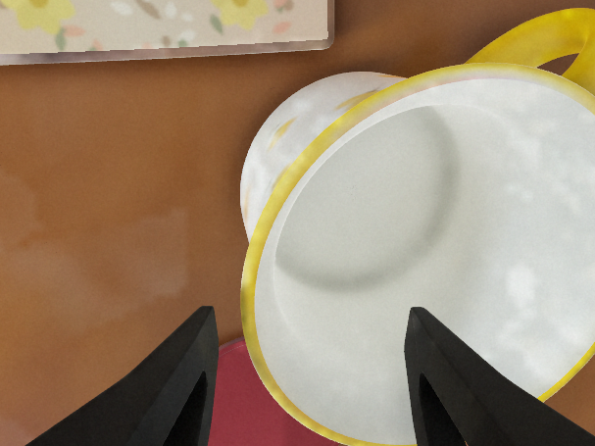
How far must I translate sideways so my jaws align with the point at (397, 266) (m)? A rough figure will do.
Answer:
0.04 m to the right.
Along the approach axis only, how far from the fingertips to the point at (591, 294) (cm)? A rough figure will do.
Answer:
Approx. 2 cm.
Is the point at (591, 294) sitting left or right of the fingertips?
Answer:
The answer is right.
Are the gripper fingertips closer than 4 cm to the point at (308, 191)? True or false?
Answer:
False.
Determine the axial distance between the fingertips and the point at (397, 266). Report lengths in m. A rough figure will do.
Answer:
Roughly 0.08 m.
